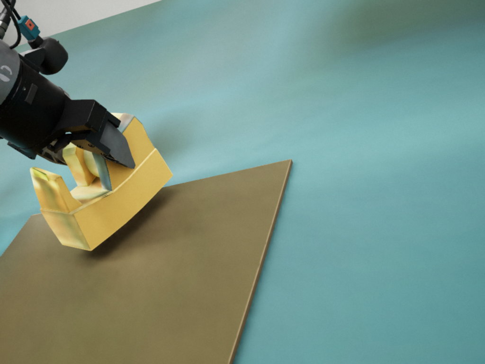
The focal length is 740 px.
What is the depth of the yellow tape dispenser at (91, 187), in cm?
74.6
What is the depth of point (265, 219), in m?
0.679
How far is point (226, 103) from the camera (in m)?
0.981
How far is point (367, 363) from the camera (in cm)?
48.7
